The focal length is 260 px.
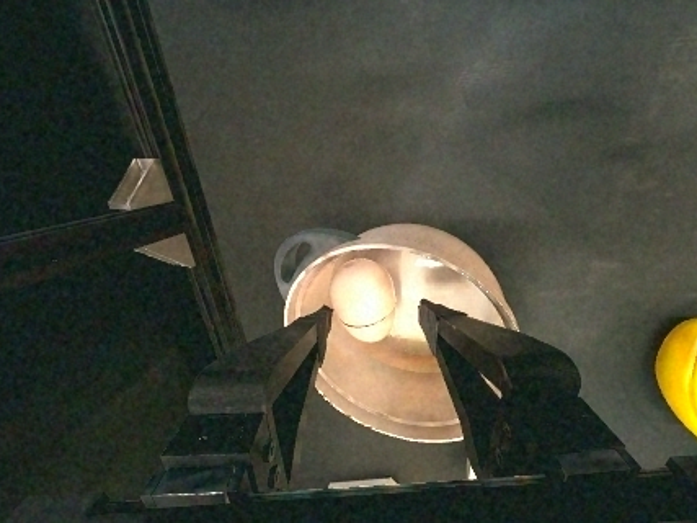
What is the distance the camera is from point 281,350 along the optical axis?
87 millimetres

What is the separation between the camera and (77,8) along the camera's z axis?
0.164m

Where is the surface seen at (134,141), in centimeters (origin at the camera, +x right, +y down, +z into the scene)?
(-14.1, -8.1, 19.5)

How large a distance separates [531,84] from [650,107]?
4.6cm

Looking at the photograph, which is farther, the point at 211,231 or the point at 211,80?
the point at 211,231

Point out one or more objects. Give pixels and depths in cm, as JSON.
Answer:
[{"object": "toy boiled egg", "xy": [364, 278], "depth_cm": 14.2}]

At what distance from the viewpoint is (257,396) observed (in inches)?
2.76

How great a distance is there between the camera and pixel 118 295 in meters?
0.192

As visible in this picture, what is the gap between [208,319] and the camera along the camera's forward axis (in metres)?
0.243

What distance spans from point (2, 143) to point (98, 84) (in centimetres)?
6.1

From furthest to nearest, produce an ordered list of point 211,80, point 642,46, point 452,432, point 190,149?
point 190,149, point 211,80, point 452,432, point 642,46

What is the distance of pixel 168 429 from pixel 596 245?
32.5 cm

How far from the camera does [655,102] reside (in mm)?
93

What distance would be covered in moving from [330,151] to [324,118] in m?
0.017

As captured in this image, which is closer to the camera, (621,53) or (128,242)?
(621,53)

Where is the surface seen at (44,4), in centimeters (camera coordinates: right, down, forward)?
(-15.1, -12.9, 15.0)

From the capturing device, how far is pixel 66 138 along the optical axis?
0.162 meters

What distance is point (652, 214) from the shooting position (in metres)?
0.106
